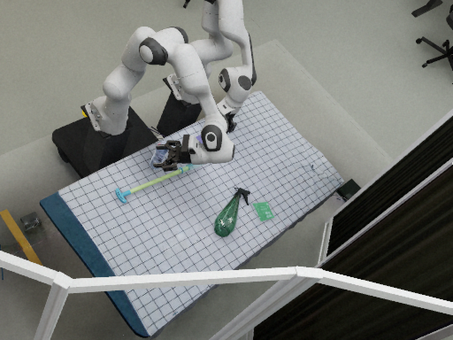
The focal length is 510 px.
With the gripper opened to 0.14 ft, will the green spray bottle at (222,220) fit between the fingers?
Nope

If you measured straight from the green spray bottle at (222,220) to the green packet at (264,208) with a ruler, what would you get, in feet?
1.0 ft

